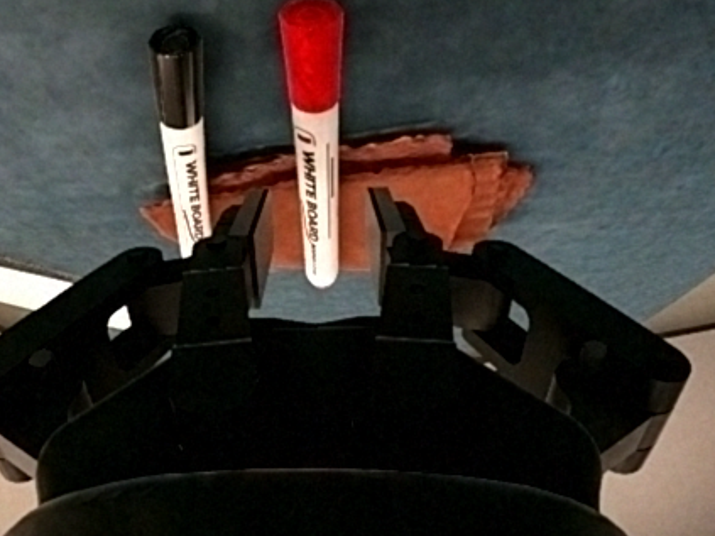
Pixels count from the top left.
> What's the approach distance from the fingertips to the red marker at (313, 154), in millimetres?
12 mm
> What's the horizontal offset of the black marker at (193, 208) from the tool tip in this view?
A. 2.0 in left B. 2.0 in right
A
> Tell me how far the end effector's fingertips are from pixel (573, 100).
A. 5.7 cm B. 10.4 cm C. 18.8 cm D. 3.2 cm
B
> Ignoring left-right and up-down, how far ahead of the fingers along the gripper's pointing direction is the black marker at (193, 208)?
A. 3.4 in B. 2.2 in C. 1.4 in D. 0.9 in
C
